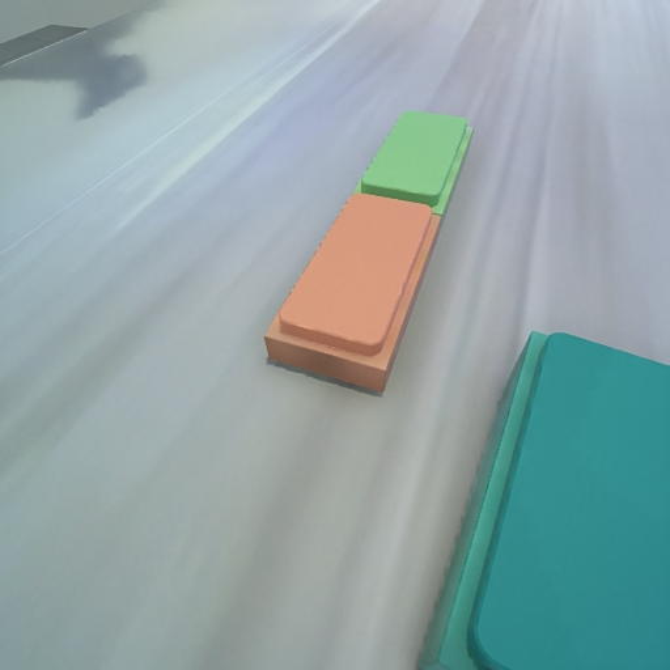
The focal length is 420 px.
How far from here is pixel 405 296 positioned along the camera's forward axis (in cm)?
11.2

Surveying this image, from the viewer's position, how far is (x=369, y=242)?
119 mm

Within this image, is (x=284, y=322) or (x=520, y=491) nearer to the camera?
(x=520, y=491)

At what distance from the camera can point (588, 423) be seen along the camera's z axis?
0.234ft

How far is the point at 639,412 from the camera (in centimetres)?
7.2

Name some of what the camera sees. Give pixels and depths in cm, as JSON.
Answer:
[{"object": "orange flat brick", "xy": [390, 257], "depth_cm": 11.5}]

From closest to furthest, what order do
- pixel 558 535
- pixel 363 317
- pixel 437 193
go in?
pixel 558 535 → pixel 363 317 → pixel 437 193

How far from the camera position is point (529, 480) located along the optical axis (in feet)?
0.21

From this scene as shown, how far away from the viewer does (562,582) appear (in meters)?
0.06

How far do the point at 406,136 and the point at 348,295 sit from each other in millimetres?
87

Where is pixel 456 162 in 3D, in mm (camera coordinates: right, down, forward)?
(44, -63, 154)

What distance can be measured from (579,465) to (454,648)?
0.107ft

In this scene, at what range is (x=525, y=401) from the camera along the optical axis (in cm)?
8.0

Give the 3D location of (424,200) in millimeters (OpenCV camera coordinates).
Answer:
(29, -43, 136)

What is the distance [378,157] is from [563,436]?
115 millimetres

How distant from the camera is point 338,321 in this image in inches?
3.96

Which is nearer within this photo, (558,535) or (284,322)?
(558,535)
